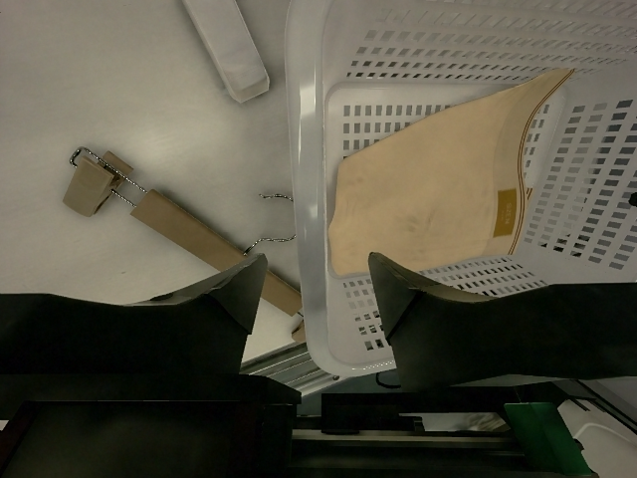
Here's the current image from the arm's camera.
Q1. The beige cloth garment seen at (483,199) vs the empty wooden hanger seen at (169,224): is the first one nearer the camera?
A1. No.

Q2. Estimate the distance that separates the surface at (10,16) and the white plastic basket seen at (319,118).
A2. 215 mm.

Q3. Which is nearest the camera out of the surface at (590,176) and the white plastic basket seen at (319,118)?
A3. The white plastic basket seen at (319,118).

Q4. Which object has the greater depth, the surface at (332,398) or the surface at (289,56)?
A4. The surface at (289,56).

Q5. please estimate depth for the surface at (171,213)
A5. 186 mm.

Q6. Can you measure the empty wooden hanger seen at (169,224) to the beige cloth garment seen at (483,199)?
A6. 330 mm.

